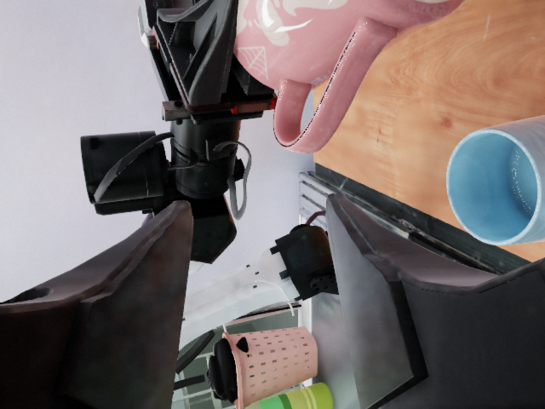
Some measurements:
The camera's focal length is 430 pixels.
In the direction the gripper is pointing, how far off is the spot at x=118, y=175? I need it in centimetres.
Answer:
12.6cm
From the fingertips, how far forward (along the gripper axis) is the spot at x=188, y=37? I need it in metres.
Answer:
0.181m
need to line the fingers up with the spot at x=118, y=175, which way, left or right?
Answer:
Left
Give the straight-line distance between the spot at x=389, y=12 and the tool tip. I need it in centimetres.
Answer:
8.9cm
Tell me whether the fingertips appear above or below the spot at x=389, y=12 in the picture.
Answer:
Below
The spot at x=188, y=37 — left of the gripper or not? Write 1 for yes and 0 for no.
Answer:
1
